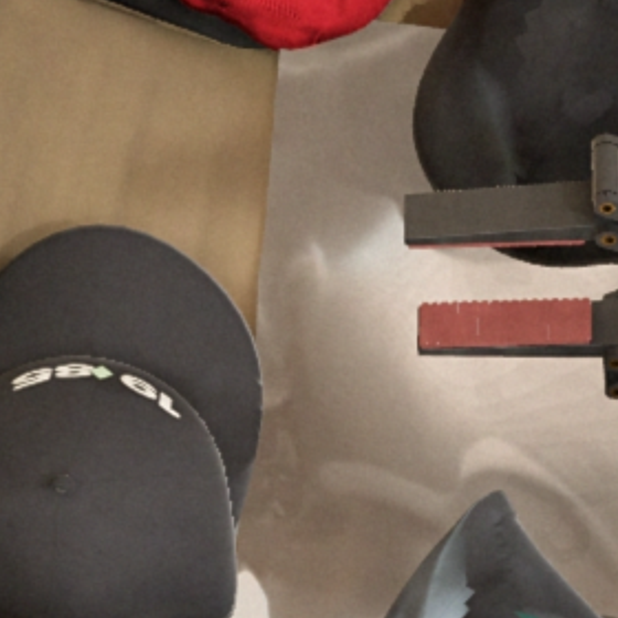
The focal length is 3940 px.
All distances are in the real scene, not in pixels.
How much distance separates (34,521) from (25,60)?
318 mm

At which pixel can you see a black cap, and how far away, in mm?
[129,446], 1612 mm

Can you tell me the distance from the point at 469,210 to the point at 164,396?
0.616ft

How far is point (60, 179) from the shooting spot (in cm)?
179.3

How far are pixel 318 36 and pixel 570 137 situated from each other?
16.0 centimetres

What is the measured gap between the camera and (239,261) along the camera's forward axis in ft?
5.868

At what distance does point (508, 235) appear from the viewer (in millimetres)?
1534

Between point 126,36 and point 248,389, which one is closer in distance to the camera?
point 248,389

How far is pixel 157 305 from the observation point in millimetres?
1718

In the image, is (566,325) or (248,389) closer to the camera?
(566,325)

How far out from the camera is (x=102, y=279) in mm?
1720

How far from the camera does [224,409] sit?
5.585 ft

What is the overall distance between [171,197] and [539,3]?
0.190 meters

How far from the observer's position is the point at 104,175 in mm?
1800

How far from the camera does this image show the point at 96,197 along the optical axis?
5.879ft

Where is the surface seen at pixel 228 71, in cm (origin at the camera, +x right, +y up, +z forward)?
(-3.8, 11.1, 185.2)

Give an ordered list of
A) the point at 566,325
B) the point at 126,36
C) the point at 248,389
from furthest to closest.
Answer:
the point at 126,36
the point at 248,389
the point at 566,325

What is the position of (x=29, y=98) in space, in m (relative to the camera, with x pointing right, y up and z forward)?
(-0.129, 0.097, 1.817)
